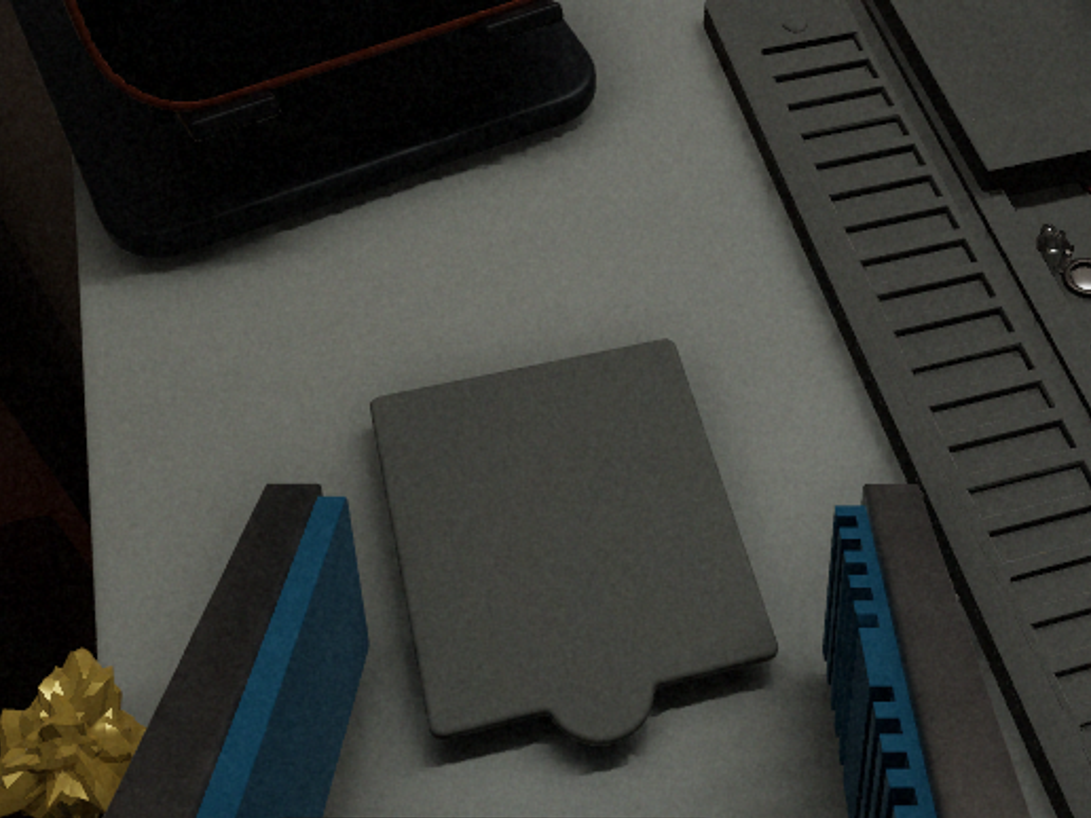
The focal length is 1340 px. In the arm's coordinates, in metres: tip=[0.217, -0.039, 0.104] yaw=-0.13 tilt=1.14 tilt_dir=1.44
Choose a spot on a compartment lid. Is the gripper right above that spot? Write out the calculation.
Compartment lid: at (571, 463)
Going straight down, the gripper lands at: (596, 608)
Gap right in the image ≈ -0.004 m
Gap up in the image ≈ 0.021 m
Image right, in the arm's axes = (cos(yaw), sin(yaw)) = (cos(-0.13), sin(-0.13)) = (0.992, -0.130)
Image up, in the arm's axes = (-sin(yaw), cos(yaw)) = (0.130, 0.992)
Move = gap right × image right + gap up × image up = -0.004 × (0.992, -0.130) + 0.021 × (0.130, 0.992) = (-0.001, 0.021) m
Goal = tip + move = (0.217, -0.039) + (-0.001, 0.021) = (0.216, -0.018) m
Distance to move = √((-0.001)² + 0.021²) = 0.021 m
Lined up (within 0.02 m)? 0.021 ≥ 0.02, so no
